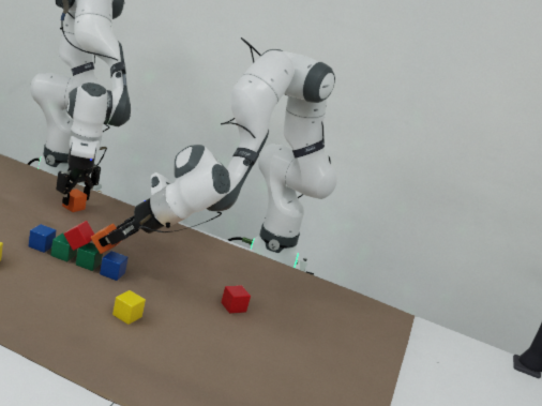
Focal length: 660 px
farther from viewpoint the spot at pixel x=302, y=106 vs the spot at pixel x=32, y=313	The spot at pixel x=302, y=106
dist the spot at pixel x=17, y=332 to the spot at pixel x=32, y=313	0.08m
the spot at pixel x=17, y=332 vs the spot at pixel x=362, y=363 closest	The spot at pixel x=17, y=332
